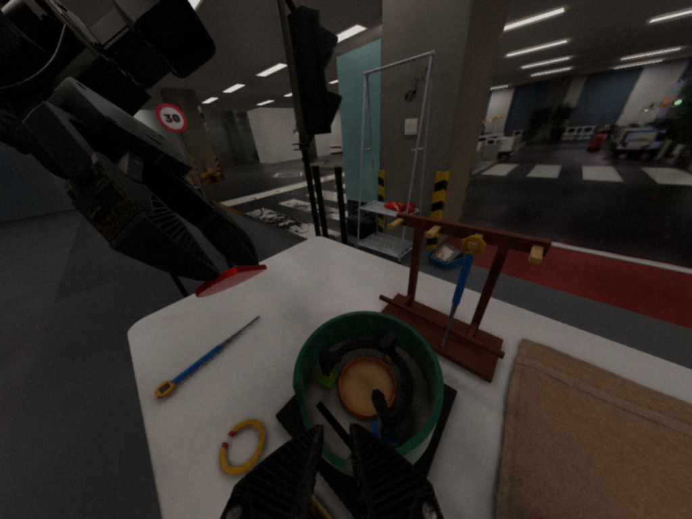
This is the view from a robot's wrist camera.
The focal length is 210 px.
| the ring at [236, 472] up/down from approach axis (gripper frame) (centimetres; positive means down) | 15.5 |
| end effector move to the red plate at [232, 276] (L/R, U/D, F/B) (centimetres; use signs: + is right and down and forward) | -7.6, -9.3, 2.4 |
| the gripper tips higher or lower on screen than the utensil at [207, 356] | lower |
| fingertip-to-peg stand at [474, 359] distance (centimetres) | 31.5 |
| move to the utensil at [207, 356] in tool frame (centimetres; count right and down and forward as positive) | -25.7, 7.7, 26.4 |
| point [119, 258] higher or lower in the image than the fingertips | higher |
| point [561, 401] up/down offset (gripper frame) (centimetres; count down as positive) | 9.1 |
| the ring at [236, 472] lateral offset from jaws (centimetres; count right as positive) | -12.9 |
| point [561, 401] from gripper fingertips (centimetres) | 35.5 |
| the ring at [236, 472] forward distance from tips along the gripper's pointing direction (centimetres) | 12.8 |
